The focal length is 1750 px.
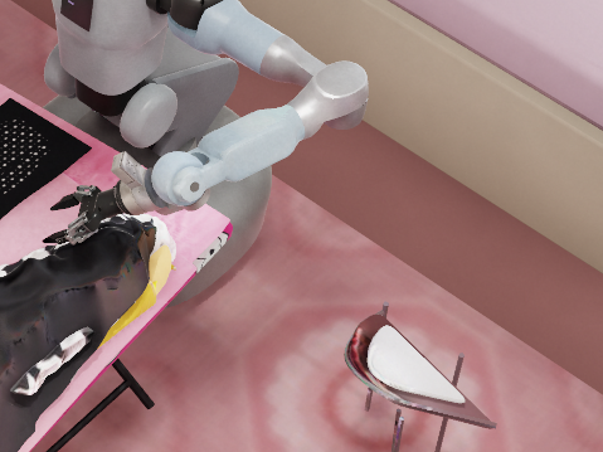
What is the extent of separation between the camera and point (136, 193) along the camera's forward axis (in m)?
3.082

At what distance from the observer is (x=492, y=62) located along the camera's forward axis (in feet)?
13.416

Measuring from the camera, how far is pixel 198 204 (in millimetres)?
3092

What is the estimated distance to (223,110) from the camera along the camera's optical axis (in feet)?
13.409

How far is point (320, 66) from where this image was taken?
10.682 ft

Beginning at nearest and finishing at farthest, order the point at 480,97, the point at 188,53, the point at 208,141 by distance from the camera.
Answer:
the point at 208,141, the point at 188,53, the point at 480,97

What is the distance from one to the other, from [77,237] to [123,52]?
1.570 ft

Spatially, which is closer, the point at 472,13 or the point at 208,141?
the point at 208,141

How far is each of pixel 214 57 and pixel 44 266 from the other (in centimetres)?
81.7

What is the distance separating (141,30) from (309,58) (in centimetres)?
36.8

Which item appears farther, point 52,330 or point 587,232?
point 587,232

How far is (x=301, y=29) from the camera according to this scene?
4.412 meters

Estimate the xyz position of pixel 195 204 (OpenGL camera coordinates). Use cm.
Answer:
(-18.7, 3.8, -309.0)

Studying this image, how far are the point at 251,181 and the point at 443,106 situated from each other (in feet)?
1.867

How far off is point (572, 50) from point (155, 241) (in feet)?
3.652

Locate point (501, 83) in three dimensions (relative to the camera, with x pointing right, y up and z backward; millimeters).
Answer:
(466, 331, -4071)

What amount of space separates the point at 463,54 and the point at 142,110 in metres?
0.899

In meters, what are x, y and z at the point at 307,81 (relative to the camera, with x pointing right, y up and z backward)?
(0.012, 0.269, -3.251)

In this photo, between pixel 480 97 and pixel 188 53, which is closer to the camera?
pixel 188 53

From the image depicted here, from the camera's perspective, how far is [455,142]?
4288 millimetres

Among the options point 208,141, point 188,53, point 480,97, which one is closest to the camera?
point 208,141

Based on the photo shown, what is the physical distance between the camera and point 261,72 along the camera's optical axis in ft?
10.713

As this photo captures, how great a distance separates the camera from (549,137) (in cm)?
406.7
